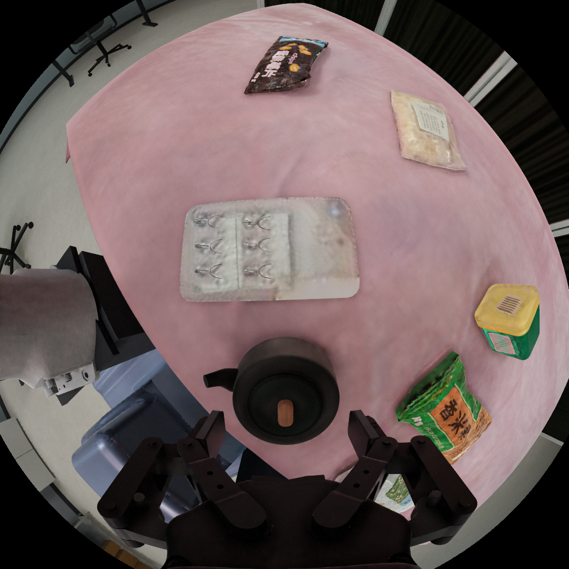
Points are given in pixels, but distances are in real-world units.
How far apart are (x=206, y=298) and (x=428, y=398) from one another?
264 mm

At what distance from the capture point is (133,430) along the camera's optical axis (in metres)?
0.239

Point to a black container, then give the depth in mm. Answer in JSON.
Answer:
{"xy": [255, 368], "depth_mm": 158}

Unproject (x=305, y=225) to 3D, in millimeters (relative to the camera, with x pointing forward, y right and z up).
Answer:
(216, 21, 59)

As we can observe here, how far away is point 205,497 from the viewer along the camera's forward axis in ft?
0.202

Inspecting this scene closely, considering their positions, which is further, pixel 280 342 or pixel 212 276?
pixel 212 276

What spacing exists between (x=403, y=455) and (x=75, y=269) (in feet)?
1.231

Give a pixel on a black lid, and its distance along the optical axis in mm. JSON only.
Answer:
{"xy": [268, 402], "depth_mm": 150}

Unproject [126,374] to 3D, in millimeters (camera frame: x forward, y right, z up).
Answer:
(550, -511, -293)

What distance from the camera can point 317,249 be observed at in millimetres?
215

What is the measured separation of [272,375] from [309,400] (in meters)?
0.035

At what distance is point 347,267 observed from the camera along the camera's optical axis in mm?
214

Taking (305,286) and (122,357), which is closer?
(305,286)

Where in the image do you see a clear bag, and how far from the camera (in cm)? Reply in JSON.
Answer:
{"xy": [433, 119], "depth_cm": 19.7}

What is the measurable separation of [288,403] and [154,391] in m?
0.360

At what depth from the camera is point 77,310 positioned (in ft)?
0.578

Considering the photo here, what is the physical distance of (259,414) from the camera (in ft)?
0.493

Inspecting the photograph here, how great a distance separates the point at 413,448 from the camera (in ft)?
0.244

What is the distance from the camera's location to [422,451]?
70mm

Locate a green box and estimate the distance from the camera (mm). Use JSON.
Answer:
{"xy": [513, 348], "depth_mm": 159}

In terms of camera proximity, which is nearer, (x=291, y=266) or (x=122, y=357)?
(x=291, y=266)
